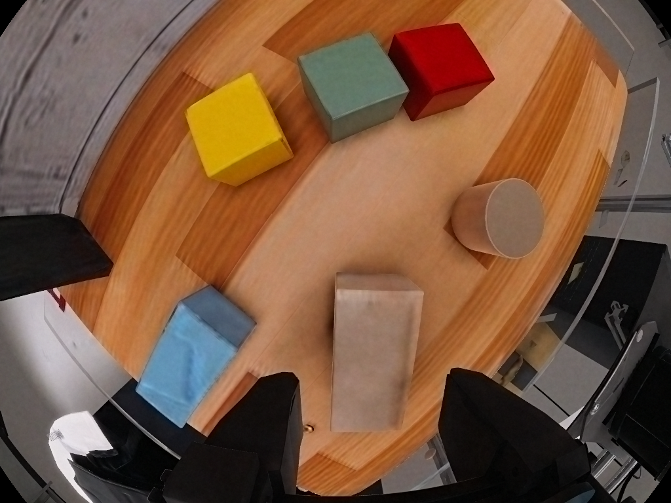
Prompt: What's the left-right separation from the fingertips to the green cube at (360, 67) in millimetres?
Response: 4 millimeters to the left

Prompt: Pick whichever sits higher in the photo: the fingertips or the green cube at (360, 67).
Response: the green cube at (360, 67)

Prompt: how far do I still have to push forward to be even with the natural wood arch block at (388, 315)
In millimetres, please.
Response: 13 millimeters

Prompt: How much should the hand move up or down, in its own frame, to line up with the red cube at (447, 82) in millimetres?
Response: 106 millimeters up

